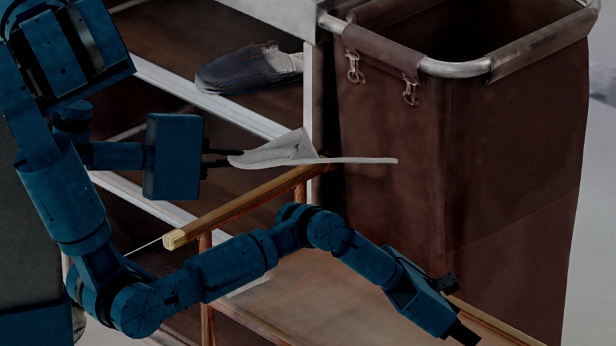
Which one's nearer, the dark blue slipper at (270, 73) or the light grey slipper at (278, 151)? the light grey slipper
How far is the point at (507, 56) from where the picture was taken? roughly 10.9 feet
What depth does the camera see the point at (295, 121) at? roughly 12.2 feet
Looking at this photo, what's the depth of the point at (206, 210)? roughly 13.2 feet
